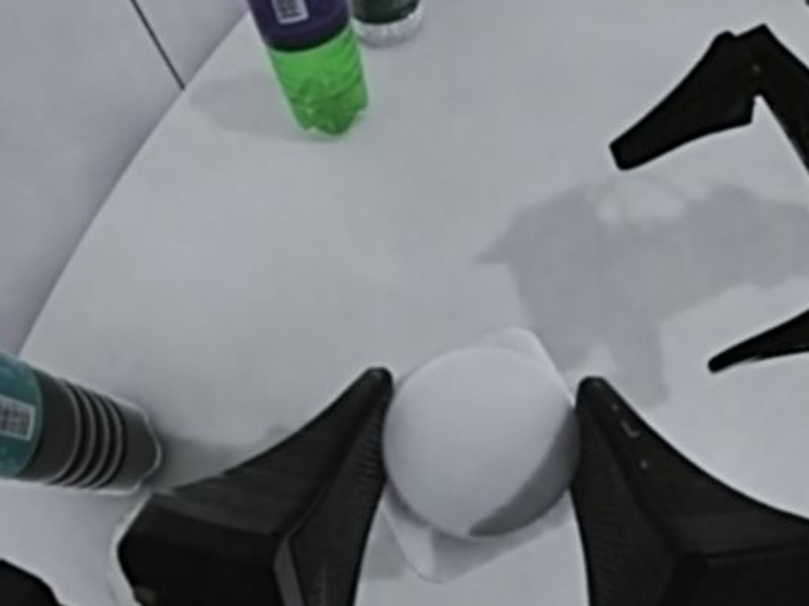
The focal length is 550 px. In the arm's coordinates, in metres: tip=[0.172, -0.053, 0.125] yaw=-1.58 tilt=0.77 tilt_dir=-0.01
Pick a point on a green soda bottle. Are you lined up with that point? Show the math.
Green soda bottle: pixel (296, 17)
Spot straight below the gripper: (475, 443)
Offset right in the picture ≈ -0.110 m
Offset up in the picture ≈ 0.211 m
Picture right, in the arm's axes = (cos(yaw), sin(yaw)) = (cos(-1.58), sin(-1.58)) = (-0.009, -1.000)
Picture up, in the arm's axes = (-sin(yaw), cos(yaw)) = (1.000, -0.009)
Move = offset right × picture right + offset up × picture up = -0.110 × (-0.009, -1.000) + 0.211 × (1.000, -0.009) = (0.212, 0.108) m
Goal = tip + move = (0.172, -0.053) + (0.212, 0.108) = (0.384, 0.055) m
Length of the move = √(0.212² + 0.108²) = 0.238 m
Lined up (within 0.02 m)? 0.238 ≥ 0.02, so no
